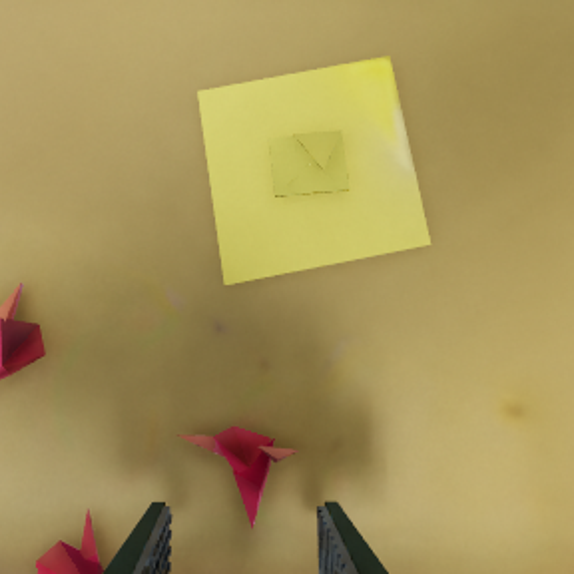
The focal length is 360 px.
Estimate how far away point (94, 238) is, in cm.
17.3
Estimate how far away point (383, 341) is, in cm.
16.6
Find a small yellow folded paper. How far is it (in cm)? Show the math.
Pixel: (309, 160)
Edges: (271, 167), (344, 160)
Apparent size = sqrt((344 - 271)^2 + (167 - 160)^2) = 73 px
Physical size: about 3.6 cm
Depth = focal length * physical size / apparent size = 360 * 3.6 / 73 = 17.8 cm
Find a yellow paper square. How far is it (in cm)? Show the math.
Pixel: (371, 138)
Edges: (211, 188), (410, 148)
Apparent size = sqrt((410 - 211)^2 + (188 - 148)^2) = 203 px
Physical size: about 10.0 cm
Depth = focal length * physical size / apparent size = 360 * 10.0 / 203 = 17.7 cm
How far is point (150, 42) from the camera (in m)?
0.186
